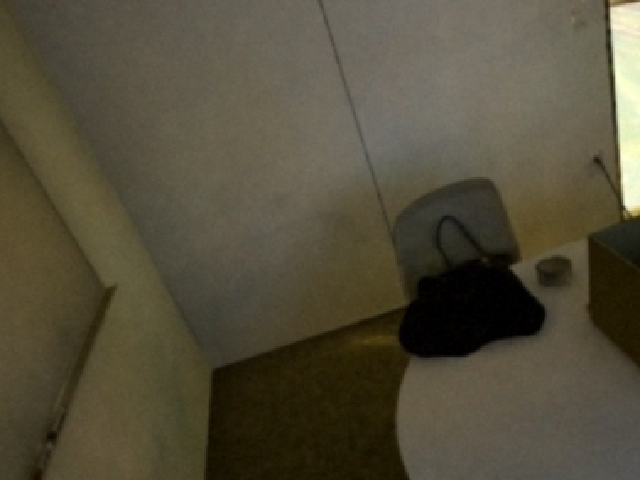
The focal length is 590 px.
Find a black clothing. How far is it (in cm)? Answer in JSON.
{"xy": [505, 310], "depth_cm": 168.9}
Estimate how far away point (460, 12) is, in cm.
258.7
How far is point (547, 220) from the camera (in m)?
3.12
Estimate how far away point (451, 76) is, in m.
2.72
